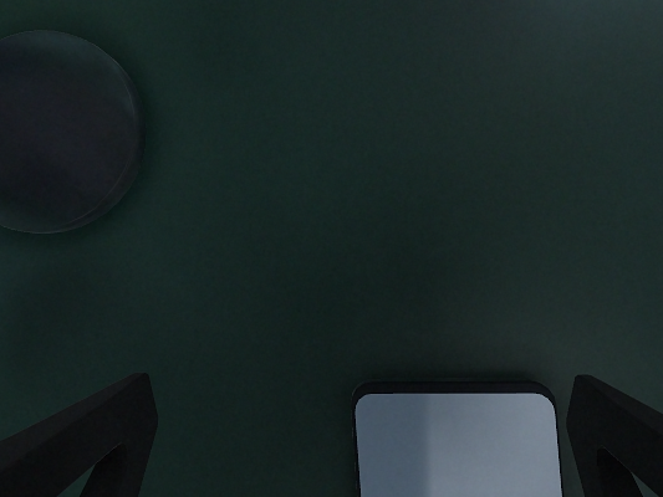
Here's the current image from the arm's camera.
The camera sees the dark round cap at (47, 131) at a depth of 186 mm.
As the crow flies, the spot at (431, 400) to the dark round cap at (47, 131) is 157 mm.
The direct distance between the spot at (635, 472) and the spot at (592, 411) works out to 16 mm.
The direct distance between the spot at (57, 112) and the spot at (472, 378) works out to 167 mm.
